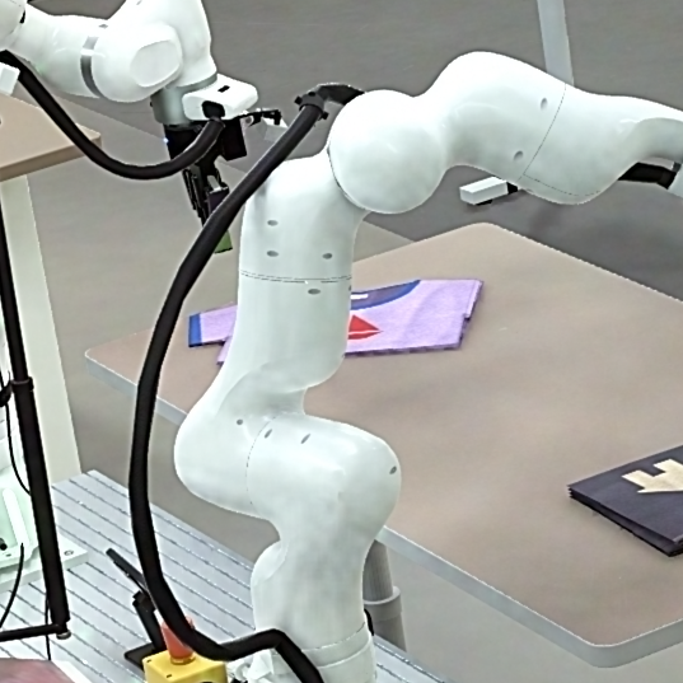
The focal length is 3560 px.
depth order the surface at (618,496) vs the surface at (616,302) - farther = The surface at (616,302)
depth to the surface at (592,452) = 3.96 meters
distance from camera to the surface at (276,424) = 3.46 meters
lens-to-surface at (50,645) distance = 4.04 meters
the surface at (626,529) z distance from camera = 3.75 meters
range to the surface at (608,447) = 3.97 meters
